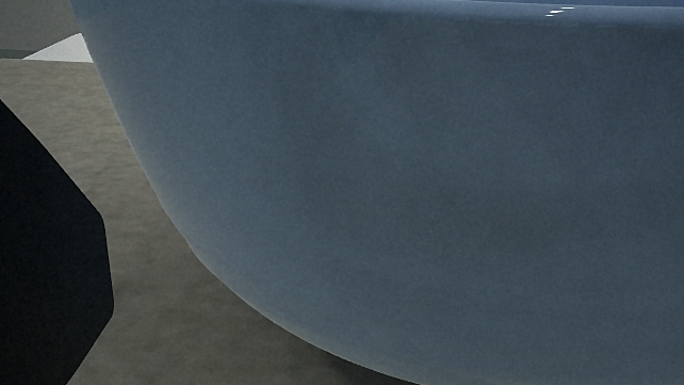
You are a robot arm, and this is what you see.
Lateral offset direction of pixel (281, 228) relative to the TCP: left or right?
left
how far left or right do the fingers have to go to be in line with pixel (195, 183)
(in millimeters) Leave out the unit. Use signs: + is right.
-37
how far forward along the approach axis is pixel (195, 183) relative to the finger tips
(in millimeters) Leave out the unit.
43
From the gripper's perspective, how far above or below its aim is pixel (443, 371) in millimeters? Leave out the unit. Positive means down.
33
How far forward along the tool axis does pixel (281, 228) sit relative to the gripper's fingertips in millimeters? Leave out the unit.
33
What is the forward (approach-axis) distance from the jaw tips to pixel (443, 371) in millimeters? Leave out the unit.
34
